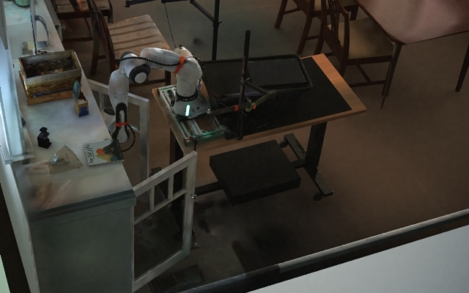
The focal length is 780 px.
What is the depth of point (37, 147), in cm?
401.6
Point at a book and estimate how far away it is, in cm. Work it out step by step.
Position in the image: (113, 154)
Opposite edges: (86, 155), (121, 149)
Apparent size = sqrt((121 - 86)**2 + (155 - 149)**2) = 36 px
Actual size ~ 18.1 cm
Distance from the camera = focal length * actual size / apparent size = 780 * 18.1 / 36 = 392.2 cm
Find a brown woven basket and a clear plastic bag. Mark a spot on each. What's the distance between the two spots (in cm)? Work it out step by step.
Brown woven basket: at (54, 83), depth ~ 421.3 cm
Clear plastic bag: at (69, 163), depth ~ 390.7 cm
Gap across the image ~ 44.9 cm
Depth gap = 421.3 - 390.7 = 30.6 cm
Straight-line distance = sqrt(gap across the image**2 + depth gap**2) = sqrt(44.9**2 + 30.6**2) = 54.3 cm
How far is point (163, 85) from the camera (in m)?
6.156
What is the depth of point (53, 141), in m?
4.056
